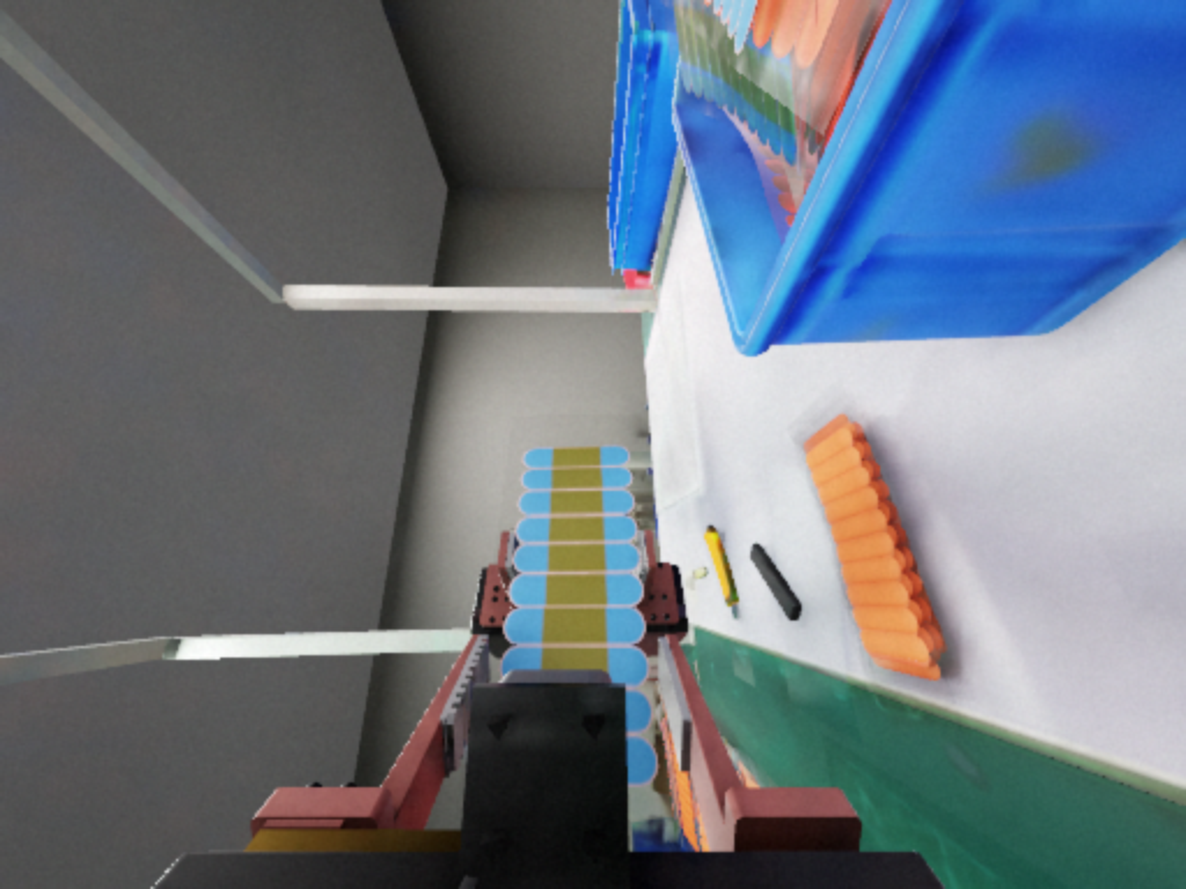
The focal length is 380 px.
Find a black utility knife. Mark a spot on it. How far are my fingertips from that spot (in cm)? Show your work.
Where the fingertips would meet: pixel (574, 657), depth: about 15.7 cm
Black utility knife: pixel (777, 579), depth: about 42.8 cm
Forward = object depth - fingertip depth = 42.8 - 15.7 = 27.1 cm
Right of the fingertips: about 21.3 cm
Down from the fingertips: about 6.4 cm
Straight-line distance = sqrt(forward^2 + right^2 + down^2) = sqrt(27.1^2 + 21.3^2 + 6.4^2) = 35.1 cm
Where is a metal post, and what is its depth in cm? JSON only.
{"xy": [242, 642], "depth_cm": 83.2}
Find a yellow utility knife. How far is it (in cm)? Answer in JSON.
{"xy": [721, 563], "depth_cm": 59.7}
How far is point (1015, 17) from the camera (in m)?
0.089
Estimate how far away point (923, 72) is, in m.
0.095
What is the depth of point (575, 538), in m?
0.195
